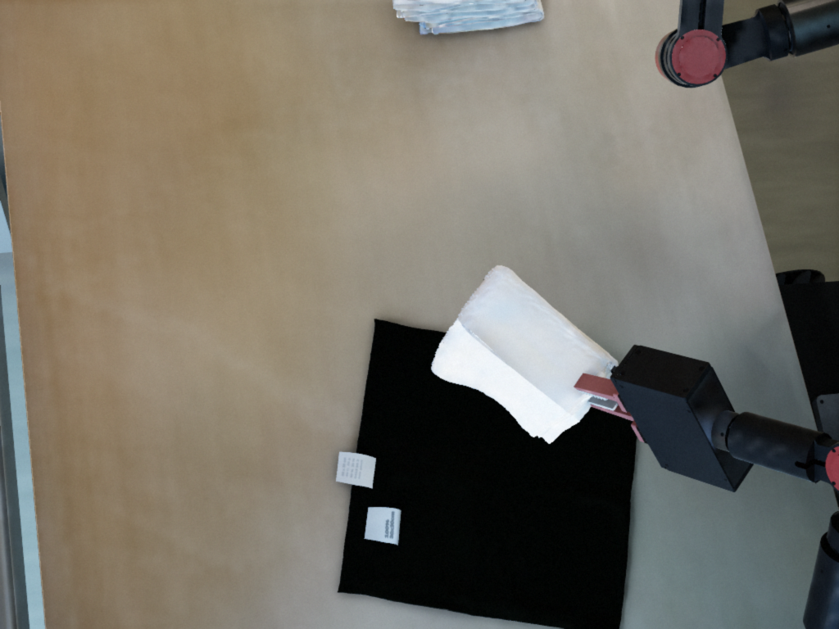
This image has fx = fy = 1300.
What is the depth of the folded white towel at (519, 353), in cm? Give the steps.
Physical span ≈ 15.5 cm
Edge pixels: (459, 313), (588, 399)
Apparent span = sqrt((588 - 459)^2 + (399 - 313)^2) = 155 px
Distance = focal length * physical span / apparent span = 1300 * 15.5 / 155 = 130.0 cm
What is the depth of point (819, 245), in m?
2.507
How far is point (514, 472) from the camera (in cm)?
147.0
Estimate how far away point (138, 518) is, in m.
1.382
